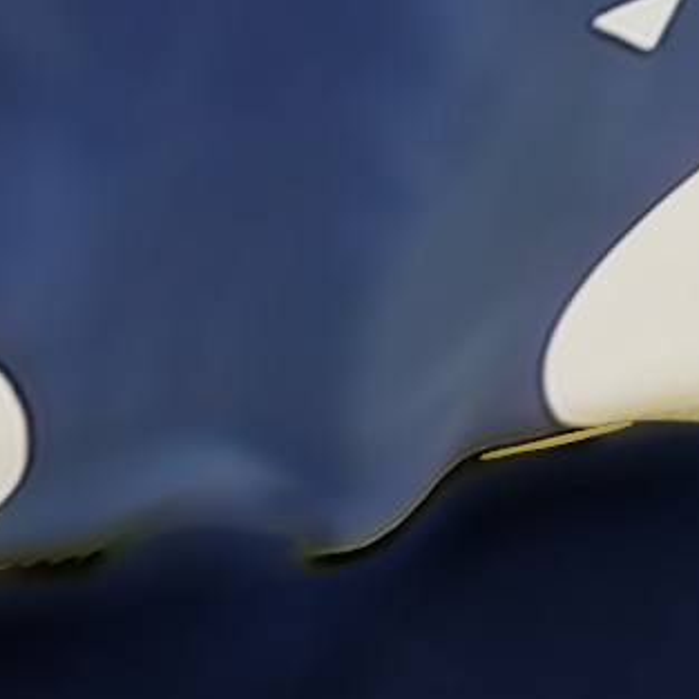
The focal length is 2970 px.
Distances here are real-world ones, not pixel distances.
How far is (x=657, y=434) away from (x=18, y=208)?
0.280 m

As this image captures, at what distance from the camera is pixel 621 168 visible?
826 mm

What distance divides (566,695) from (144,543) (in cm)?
20.6

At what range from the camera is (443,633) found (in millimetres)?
950

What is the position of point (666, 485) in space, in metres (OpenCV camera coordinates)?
(0.100, 0.043, 0.946)

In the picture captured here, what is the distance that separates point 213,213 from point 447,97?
0.068 meters

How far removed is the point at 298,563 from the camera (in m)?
0.876

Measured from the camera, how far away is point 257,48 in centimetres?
73.4

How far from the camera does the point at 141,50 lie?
2.333 ft

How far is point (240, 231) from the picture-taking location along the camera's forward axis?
77.6 cm

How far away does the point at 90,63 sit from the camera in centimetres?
70.4

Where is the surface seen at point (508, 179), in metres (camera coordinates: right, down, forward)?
(0.043, -0.046, 0.807)

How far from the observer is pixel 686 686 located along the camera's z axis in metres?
1.027

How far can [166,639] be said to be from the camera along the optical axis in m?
0.885

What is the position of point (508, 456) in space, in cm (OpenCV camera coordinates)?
(4.8, 3.3, 90.8)
